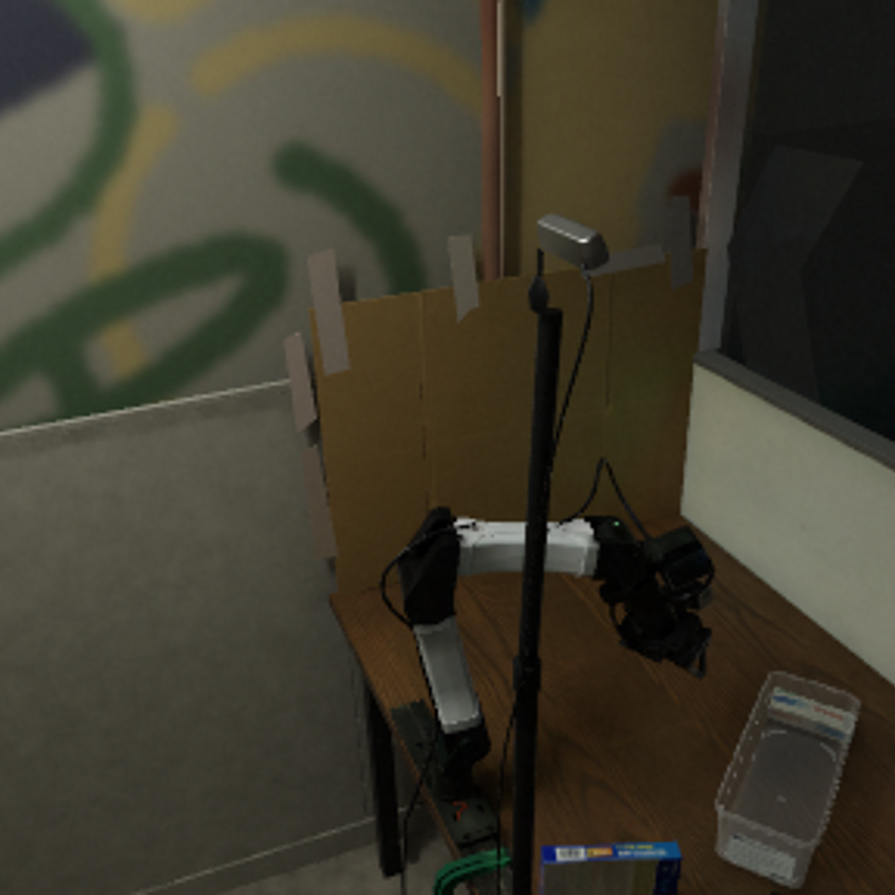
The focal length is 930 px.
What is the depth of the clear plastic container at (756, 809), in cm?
122.0
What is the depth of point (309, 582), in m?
1.842
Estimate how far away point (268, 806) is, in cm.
205.7
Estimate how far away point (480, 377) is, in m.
1.745
